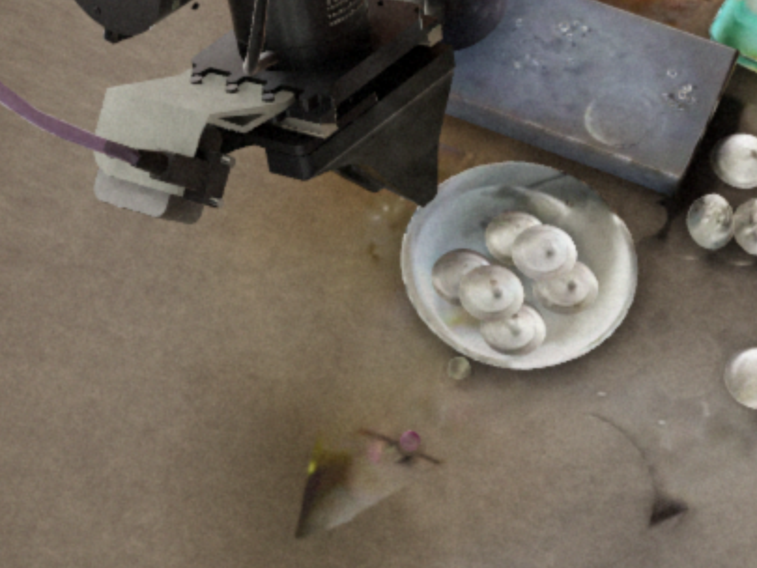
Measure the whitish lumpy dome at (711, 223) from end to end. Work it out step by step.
Physical size ≈ 2.4 cm
Edge pixels: (699, 198), (723, 245)
Apparent size = √((723 − 699)² + (245 − 198)²) = 53 px
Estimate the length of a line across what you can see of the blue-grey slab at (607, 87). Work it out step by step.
Physical size ≈ 11.3 cm
Edge pixels: (481, 41), (708, 124)
Apparent size = √((708 − 481)² + (124 − 41)²) = 242 px
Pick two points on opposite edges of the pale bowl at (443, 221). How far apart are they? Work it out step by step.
Physical size ≈ 10.6 cm
Edge pixels: (401, 265), (636, 265)
Apparent size = 636 − 401 = 235 px
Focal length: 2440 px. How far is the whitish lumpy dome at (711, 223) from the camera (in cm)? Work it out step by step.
Distance = focal length × physical size ÷ apparent size = 2440 × 2.4 ÷ 53 = 110.5 cm
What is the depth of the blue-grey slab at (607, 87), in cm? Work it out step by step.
Distance = focal length × physical size ÷ apparent size = 2440 × 11.3 ÷ 242 = 113.9 cm
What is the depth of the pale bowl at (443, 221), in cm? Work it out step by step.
Distance = focal length × physical size ÷ apparent size = 2440 × 10.6 ÷ 235 = 110.1 cm
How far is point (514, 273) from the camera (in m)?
1.117
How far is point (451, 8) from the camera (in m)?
1.117
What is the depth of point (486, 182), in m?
1.124
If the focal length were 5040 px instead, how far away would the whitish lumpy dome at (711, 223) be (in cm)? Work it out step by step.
Distance = focal length × physical size ÷ apparent size = 5040 × 2.4 ÷ 53 = 228.2 cm
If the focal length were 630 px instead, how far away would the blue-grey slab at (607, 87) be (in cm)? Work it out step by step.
Distance = focal length × physical size ÷ apparent size = 630 × 11.3 ÷ 242 = 29.4 cm
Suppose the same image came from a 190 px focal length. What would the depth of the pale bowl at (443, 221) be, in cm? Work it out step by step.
Distance = focal length × physical size ÷ apparent size = 190 × 10.6 ÷ 235 = 8.6 cm
